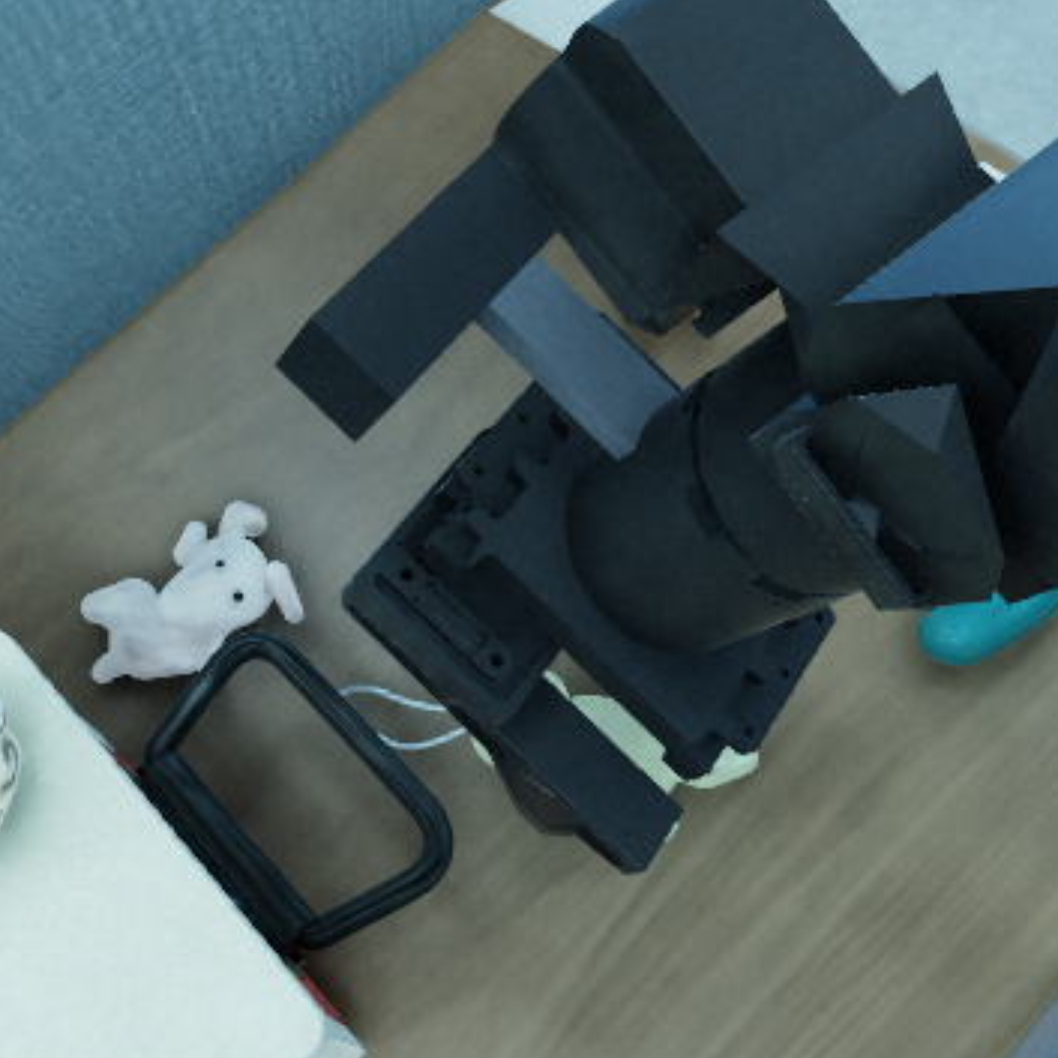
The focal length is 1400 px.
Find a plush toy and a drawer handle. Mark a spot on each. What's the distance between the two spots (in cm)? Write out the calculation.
Plush toy: at (184, 615), depth: about 46.1 cm
Drawer handle: at (184, 792), depth: about 41.5 cm
Gap across the image: about 4.8 cm
Depth gap = 46.1 - 41.5 = 4.6 cm
Straight-line distance = sqrt(gap across the image^2 + depth gap^2) = sqrt(4.8^2 + 4.6^2) = 6.6 cm
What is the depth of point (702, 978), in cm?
42.6
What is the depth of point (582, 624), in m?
0.327
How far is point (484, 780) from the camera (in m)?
0.459
